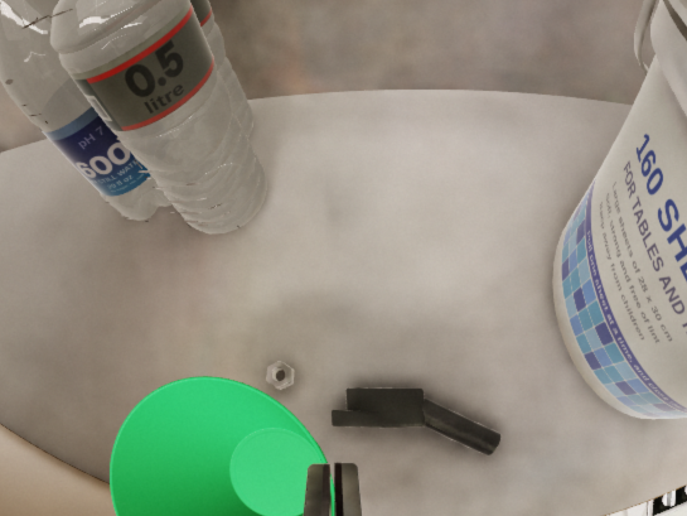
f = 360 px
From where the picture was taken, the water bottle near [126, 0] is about 4 in away.
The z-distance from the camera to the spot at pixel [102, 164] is 7 in.
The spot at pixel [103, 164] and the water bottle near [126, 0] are 5 in apart.
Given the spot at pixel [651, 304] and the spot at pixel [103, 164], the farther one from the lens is the spot at pixel [103, 164].
